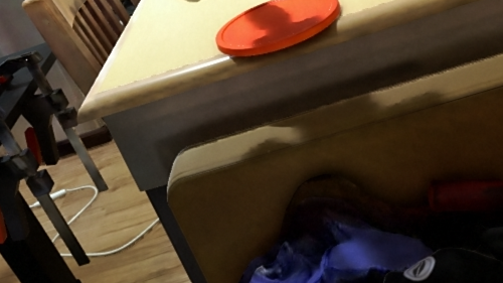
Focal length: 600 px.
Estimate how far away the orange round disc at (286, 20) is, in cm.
71.5
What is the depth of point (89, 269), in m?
1.753
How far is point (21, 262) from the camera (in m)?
0.964
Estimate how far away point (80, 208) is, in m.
2.068
